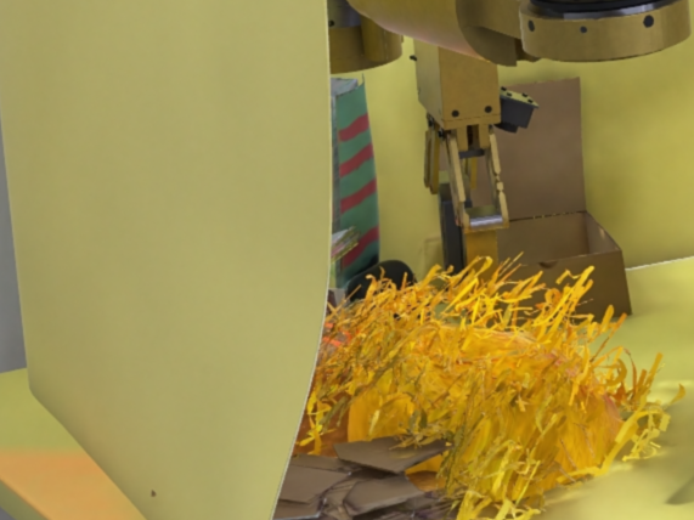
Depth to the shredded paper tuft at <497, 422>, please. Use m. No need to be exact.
2.7 m
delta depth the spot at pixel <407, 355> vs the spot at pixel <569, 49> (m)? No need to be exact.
0.4 m
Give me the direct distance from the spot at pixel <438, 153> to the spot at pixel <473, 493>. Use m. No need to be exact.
0.3 m
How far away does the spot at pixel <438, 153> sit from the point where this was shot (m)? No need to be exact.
2.9 m
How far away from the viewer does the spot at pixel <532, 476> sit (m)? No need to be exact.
2.7 m
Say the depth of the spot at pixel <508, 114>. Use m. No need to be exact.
2.9 m
